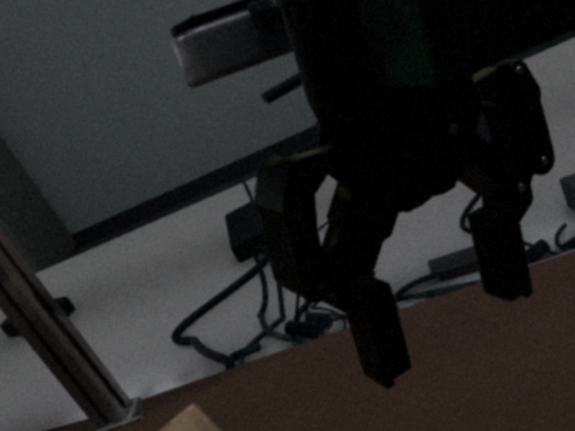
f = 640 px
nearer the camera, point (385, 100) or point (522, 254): Point (385, 100).
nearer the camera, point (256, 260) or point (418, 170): Point (418, 170).
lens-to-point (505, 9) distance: 21.7 cm.
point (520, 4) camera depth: 21.9 cm.
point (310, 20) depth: 24.9 cm.
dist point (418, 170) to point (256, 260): 82.2 cm.
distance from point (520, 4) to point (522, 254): 14.7 cm.
